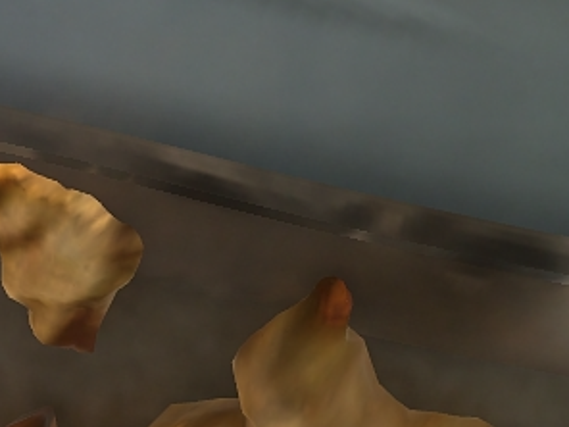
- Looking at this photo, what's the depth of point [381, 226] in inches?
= 6.7
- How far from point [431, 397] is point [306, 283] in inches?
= 1.4
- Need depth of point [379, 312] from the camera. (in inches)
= 7.3
